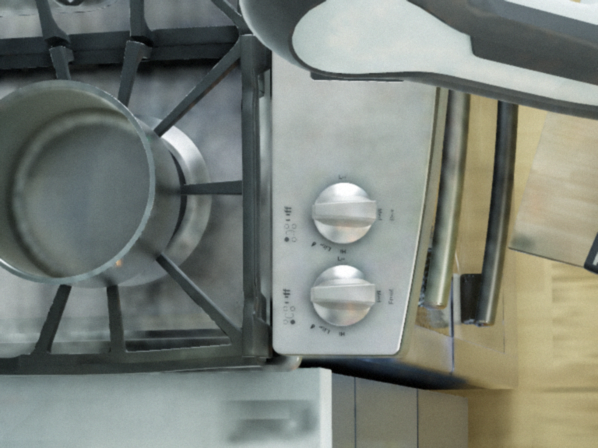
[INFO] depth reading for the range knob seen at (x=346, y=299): 6 ft
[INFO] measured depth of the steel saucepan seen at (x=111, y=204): 6 ft
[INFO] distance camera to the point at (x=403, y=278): 6 ft
